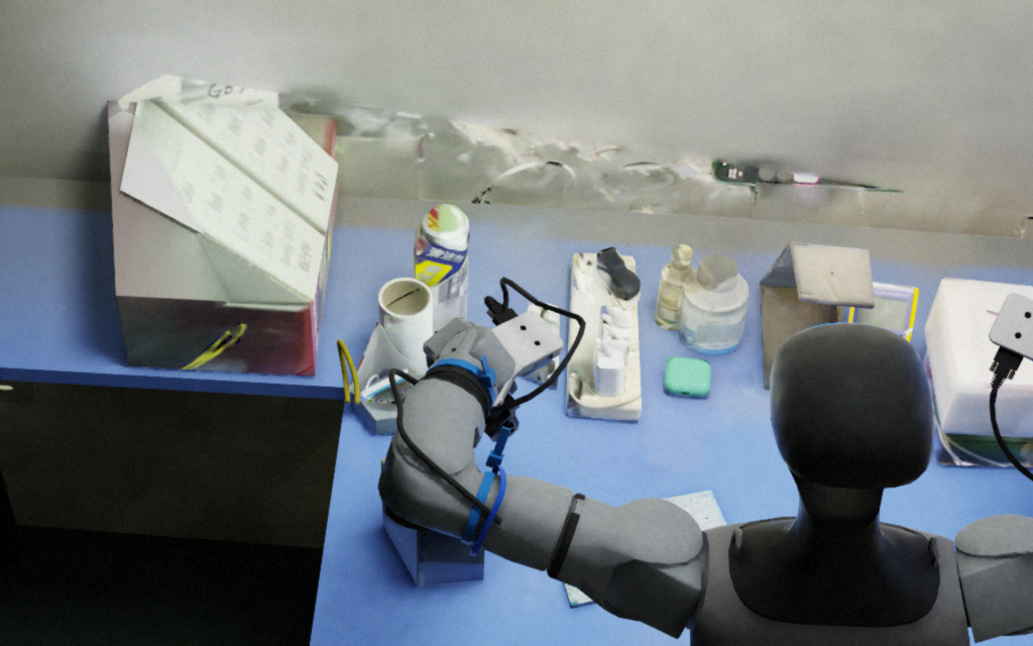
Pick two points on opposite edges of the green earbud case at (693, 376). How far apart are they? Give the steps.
Real size ≈ 4.9 cm
Edge pixels: (664, 374), (711, 378)
Size in the image = sqrt((711 - 664)^2 + (378 - 374)^2) = 47 px
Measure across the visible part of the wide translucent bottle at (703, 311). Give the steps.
Real size ≈ 7.0 cm
Edge pixels: (681, 308), (745, 317)
Size in the image = sqrt((745 - 681)^2 + (317 - 308)^2) = 65 px
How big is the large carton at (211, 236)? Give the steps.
Real size ≈ 23.6 cm
Edge pixels: (113, 231), (331, 243)
Size in the image = sqrt((331 - 113)^2 + (243 - 231)^2) = 218 px
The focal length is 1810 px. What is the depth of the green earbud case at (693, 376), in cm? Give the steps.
Distance from the camera = focal length * real size / size in the image = 1810 * 4.9 / 47 = 188.7 cm
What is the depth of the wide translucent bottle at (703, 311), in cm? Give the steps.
Distance from the camera = focal length * real size / size in the image = 1810 * 7.0 / 65 = 194.9 cm
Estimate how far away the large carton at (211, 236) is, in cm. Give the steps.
Distance from the camera = focal length * real size / size in the image = 1810 * 23.6 / 218 = 195.9 cm
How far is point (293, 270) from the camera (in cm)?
186.9
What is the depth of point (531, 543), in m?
1.36
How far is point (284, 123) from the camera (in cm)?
202.5
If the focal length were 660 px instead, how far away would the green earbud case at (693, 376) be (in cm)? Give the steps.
Distance from the camera = focal length * real size / size in the image = 660 * 4.9 / 47 = 68.8 cm
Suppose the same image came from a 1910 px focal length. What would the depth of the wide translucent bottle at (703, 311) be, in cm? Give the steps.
Distance from the camera = focal length * real size / size in the image = 1910 * 7.0 / 65 = 205.7 cm
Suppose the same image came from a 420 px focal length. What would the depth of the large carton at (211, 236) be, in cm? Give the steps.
Distance from the camera = focal length * real size / size in the image = 420 * 23.6 / 218 = 45.5 cm
